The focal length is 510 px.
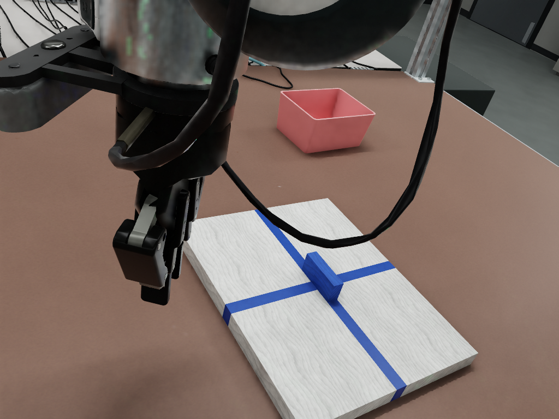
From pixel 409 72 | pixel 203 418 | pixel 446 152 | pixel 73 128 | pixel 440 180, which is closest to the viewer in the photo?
pixel 203 418

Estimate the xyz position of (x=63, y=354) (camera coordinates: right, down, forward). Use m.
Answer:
(-0.198, 0.133, 0.470)

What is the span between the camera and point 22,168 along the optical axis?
0.68 meters

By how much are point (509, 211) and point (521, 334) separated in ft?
1.02

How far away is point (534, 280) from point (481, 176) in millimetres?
293

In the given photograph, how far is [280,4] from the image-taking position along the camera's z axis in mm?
155

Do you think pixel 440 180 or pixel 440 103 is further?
pixel 440 180

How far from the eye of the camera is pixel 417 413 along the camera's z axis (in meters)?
0.51

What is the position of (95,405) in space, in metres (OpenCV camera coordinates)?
(-0.157, 0.168, 0.437)

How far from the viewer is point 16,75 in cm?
27.6

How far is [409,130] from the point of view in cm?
108.1

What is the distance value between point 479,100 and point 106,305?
1634 mm

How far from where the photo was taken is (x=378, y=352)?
0.53 metres

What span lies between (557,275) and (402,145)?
0.38 m

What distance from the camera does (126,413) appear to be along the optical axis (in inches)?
17.25

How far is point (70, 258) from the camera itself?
568 mm

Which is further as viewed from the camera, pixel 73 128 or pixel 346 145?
pixel 346 145
